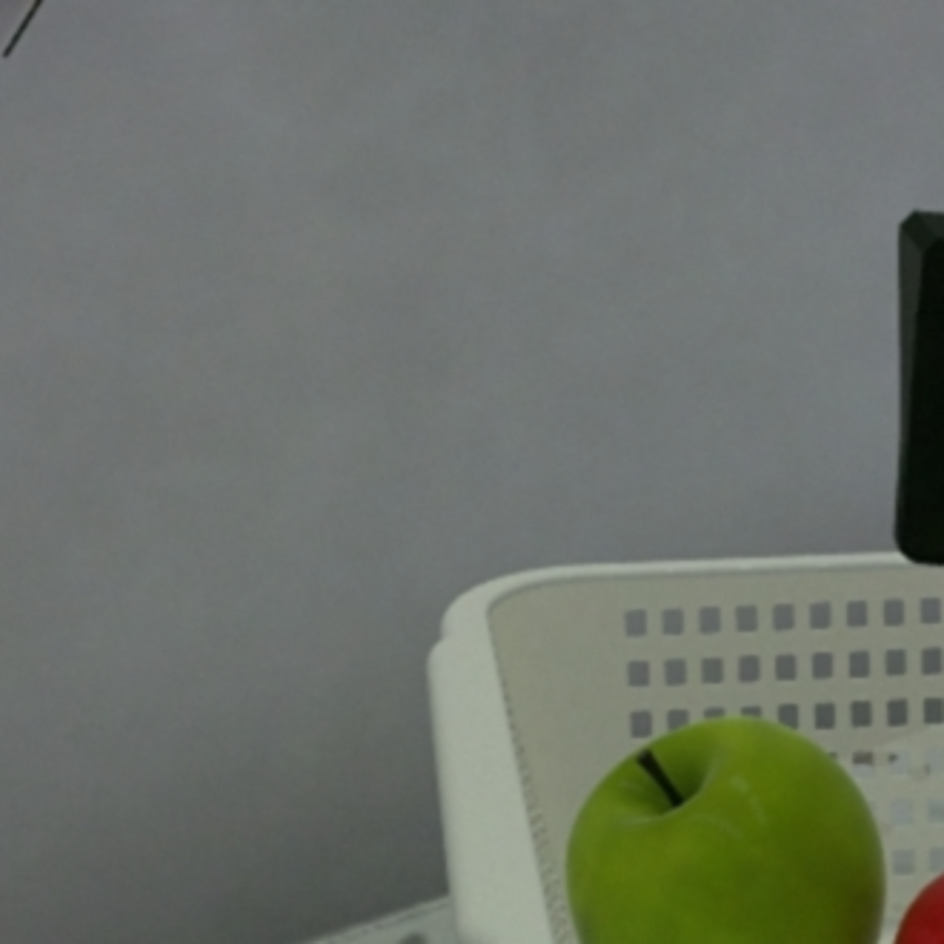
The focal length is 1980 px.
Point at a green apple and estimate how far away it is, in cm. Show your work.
Location: (776, 896)
Endpoints: (567, 882), (886, 882)
Size in pixels = 886 - 567 = 319 px
Actual size ~ 7.8 cm
Depth = focal length * actual size / size in pixels = 1980 * 7.8 / 319 = 48.4 cm
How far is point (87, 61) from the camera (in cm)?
53.2
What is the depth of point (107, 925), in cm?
59.2
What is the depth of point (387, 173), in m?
0.592
